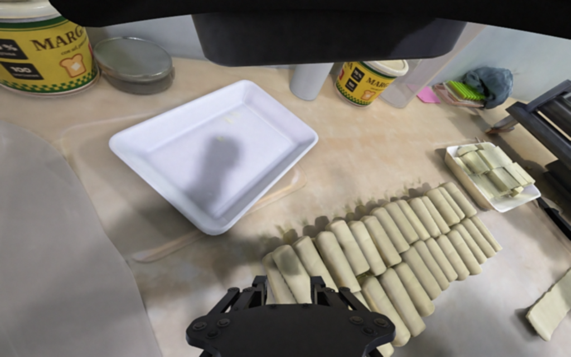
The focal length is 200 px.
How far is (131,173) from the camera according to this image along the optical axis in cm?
24.9

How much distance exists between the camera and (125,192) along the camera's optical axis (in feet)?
0.774

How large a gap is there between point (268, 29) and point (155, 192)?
0.273 m

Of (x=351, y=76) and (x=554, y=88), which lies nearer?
(x=351, y=76)

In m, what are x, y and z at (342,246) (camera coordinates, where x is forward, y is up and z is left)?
(0.239, -0.081, -0.068)

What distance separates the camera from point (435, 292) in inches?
9.79

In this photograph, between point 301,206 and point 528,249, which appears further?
point 528,249

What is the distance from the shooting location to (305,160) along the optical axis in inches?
13.91

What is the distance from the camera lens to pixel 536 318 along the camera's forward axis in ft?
1.066

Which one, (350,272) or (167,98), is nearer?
(350,272)

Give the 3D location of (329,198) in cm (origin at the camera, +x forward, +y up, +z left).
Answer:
(32.7, -3.2, -7.1)

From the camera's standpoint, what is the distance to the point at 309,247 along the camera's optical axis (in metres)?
0.222

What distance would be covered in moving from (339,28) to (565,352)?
60.3cm

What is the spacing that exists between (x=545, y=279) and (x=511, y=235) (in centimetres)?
8.8

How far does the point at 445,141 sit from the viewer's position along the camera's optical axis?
0.554m

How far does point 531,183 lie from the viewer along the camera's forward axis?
50.1 cm

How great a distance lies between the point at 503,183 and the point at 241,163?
0.595 metres
